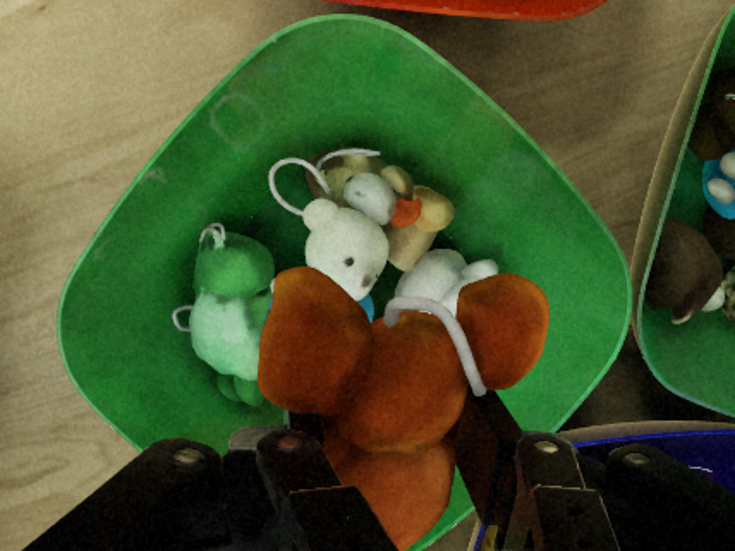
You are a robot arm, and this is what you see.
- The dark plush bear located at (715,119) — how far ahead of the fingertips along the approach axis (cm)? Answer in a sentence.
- The dark plush bear located at (715,119) lies ahead of the gripper tips, along the gripper axis, by 13.6 centimetres.
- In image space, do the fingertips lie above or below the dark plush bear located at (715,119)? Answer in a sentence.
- In the picture, the fingertips are below the dark plush bear located at (715,119).
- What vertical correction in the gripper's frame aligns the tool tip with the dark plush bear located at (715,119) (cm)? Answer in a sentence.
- The up/down offset of the dark plush bear located at (715,119) from the tool axis, in the gripper's frame, is 7.7 centimetres up.
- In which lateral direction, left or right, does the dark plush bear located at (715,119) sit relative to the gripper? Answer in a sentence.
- With the gripper as reference, the dark plush bear located at (715,119) sits to the right.
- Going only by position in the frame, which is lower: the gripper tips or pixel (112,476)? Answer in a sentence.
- In the frame, pixel (112,476) appears lower than the gripper tips.
